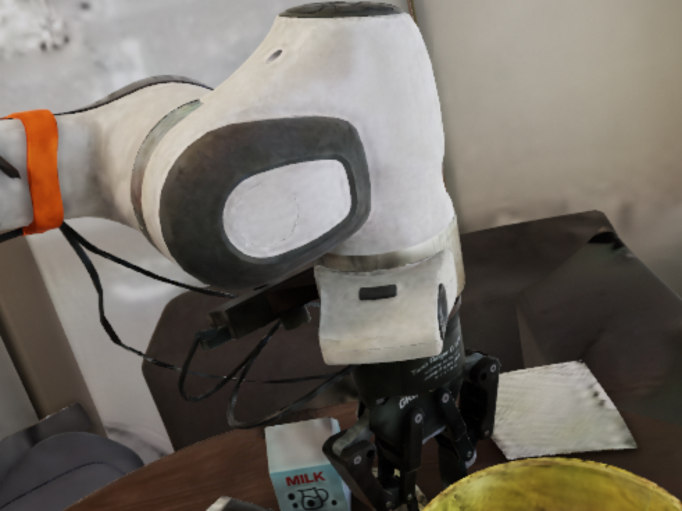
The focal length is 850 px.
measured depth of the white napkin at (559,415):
688 millimeters
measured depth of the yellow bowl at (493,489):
550 millimeters
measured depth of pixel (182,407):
1659 millimeters
